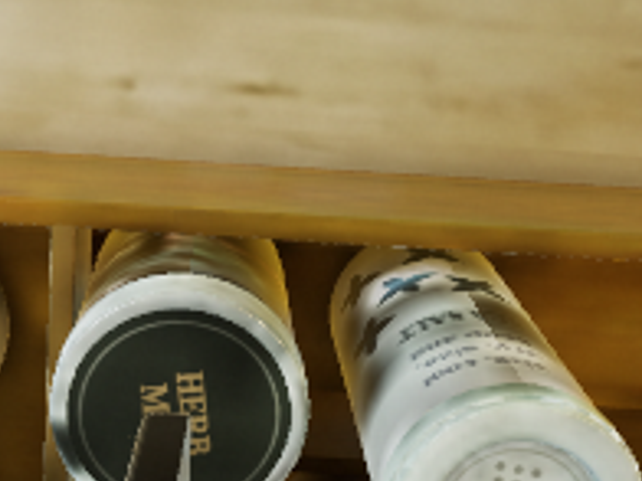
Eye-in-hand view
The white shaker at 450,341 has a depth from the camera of 10 inches.
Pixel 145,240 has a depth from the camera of 11 inches.
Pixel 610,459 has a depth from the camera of 9 inches.
